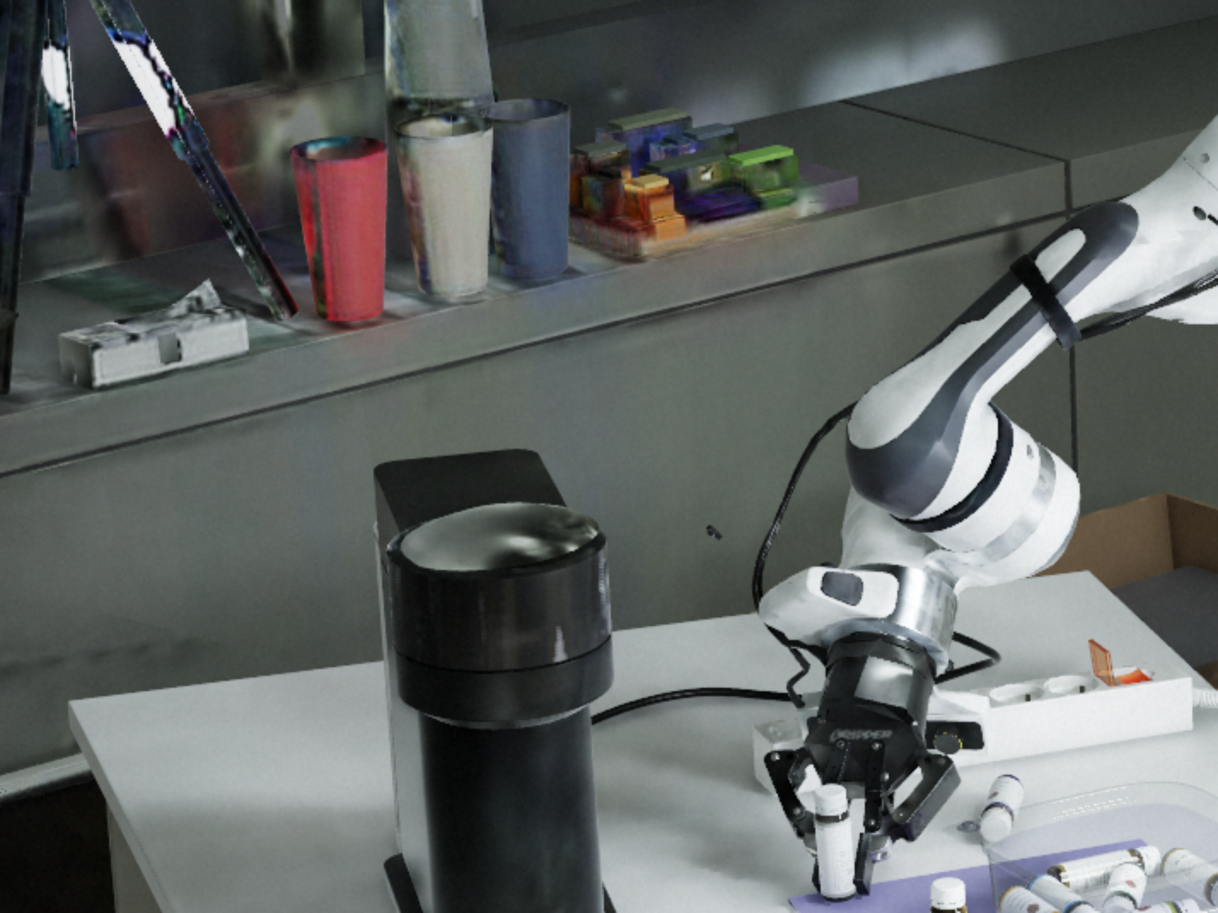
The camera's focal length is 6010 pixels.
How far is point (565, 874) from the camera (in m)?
3.887
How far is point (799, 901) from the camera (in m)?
4.024
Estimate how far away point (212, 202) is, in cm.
515.1
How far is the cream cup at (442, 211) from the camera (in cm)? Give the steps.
Physical size: about 16.2 cm
Edge pixels: (442, 114), (442, 296)
Apparent size = 296 - 114 = 182 px
Depth = focal length * physical size / apparent size = 6010 * 16.2 / 182 = 535.0 cm
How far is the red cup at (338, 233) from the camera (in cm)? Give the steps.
Physical size: about 16.1 cm
Edge pixels: (338, 136), (338, 320)
Apparent size = 320 - 136 = 184 px
Depth = focal length * physical size / apparent size = 6010 * 16.1 / 184 = 525.9 cm
